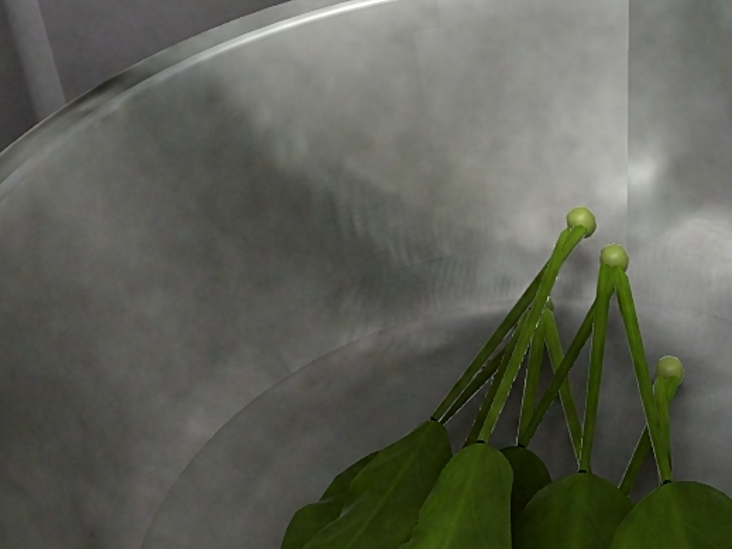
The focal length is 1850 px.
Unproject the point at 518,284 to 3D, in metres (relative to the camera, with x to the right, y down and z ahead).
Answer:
(0.057, 0.004, 0.696)

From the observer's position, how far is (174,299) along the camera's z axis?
0.654 meters

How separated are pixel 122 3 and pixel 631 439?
0.924 ft

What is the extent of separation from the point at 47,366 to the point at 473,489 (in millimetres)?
146

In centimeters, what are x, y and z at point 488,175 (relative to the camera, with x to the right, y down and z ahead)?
(4.6, -3.7, 68.7)

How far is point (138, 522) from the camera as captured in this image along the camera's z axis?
627 mm

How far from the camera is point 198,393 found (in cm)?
66.1

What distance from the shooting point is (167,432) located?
649 mm

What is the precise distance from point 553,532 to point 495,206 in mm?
160

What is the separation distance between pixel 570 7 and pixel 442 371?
141 millimetres

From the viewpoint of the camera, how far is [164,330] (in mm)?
651

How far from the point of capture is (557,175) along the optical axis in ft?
2.244

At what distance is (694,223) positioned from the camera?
672 mm

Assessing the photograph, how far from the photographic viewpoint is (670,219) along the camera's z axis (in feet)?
2.217

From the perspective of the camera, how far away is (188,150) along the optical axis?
0.651 m

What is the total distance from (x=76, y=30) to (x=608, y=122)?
9.43 inches

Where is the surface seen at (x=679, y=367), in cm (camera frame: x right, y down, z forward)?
(11.0, 3.3, 65.1)

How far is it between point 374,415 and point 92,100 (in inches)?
5.96
